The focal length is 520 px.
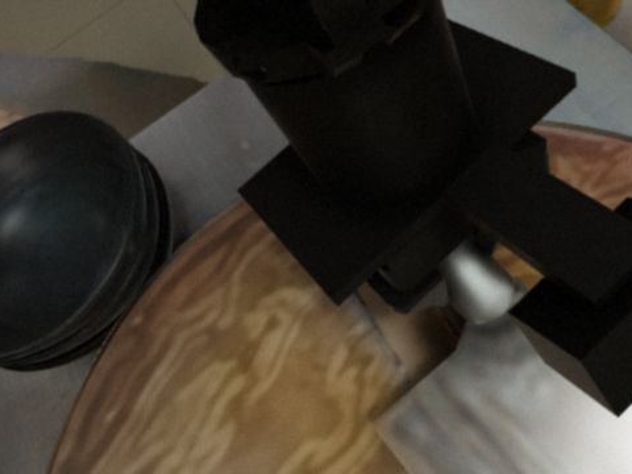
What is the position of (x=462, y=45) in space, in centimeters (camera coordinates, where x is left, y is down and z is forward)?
(-5.2, -6.8, 18.4)

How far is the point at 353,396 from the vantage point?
0.926 ft

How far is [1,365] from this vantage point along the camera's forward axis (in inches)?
13.65

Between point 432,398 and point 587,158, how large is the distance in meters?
0.166

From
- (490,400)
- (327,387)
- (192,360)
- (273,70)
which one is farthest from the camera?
(192,360)

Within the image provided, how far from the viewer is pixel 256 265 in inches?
13.05

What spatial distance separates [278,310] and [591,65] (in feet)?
1.007

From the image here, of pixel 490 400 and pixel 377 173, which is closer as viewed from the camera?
pixel 377 173

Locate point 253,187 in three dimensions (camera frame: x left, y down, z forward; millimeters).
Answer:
(23, -18, 194)

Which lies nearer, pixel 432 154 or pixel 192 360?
pixel 432 154

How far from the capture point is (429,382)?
0.765 ft

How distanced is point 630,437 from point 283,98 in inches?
7.41

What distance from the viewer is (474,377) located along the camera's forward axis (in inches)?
8.94

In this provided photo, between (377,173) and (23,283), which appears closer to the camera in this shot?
(377,173)

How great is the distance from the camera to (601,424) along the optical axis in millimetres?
205

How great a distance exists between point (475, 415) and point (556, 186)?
5.28 inches

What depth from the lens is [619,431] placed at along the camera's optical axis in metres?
0.202

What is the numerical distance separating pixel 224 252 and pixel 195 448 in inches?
4.61

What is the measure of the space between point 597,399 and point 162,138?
18.03 inches

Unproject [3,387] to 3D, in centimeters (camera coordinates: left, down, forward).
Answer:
(25.8, 12.5, 45.4)

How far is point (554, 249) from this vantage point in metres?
0.115

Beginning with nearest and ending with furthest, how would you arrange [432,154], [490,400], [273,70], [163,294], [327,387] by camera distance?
[273,70] < [432,154] < [490,400] < [327,387] < [163,294]

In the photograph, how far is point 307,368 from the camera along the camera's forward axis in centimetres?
29.7
